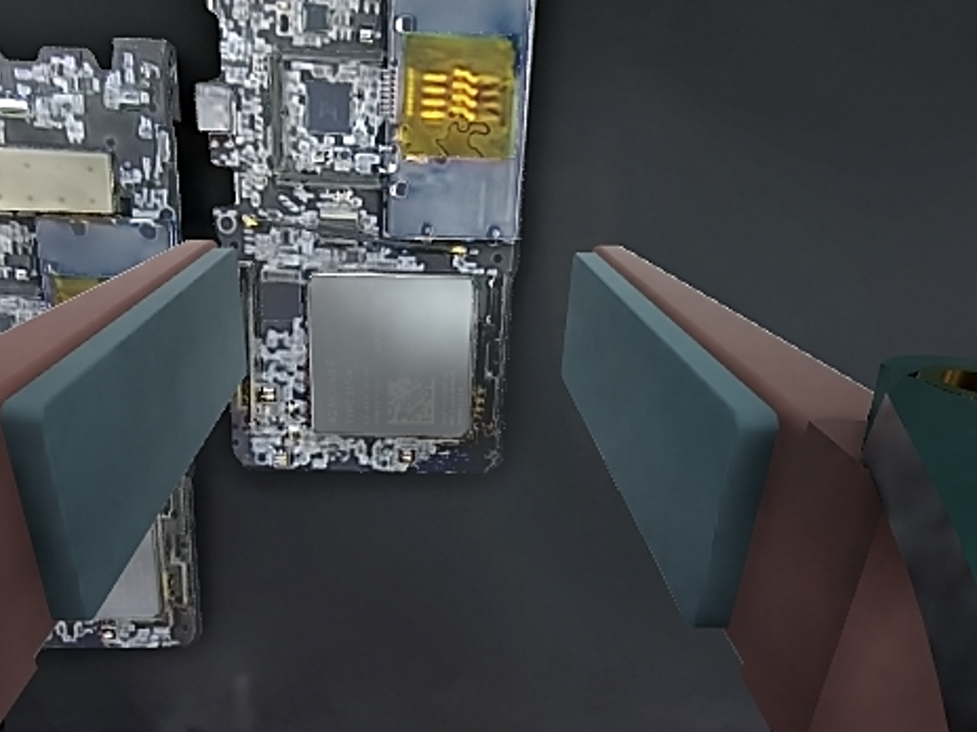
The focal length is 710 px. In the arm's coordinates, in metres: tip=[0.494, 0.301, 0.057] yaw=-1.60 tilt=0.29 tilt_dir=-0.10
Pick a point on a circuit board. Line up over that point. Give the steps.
Circuit board: pixel (396, 308)
Spot straight below the gripper: (402, 314)
Gap right in the image: about -0.001 m
Gap up in the image: about 0.001 m
Image right, in the arm's axes = (cos(yaw), sin(yaw)) = (cos(-1.60), sin(-1.60)) = (-0.029, -1.000)
Image up, in the arm's axes = (-sin(yaw), cos(yaw)) = (1.000, -0.029)
Move = gap right * image right + gap up * image up = -0.001 * (-0.029, -1.000) + 0.001 * (1.000, -0.029) = (0.001, 0.001) m
Goal = tip + move = (0.494, 0.301) + (0.001, 0.001) = (0.495, 0.302) m
Length of the move = sqrt(0.001^2 + 0.001^2) = 0.001 m
Lined up already (within 0.02 m)? 0.001 < 0.02, so yes
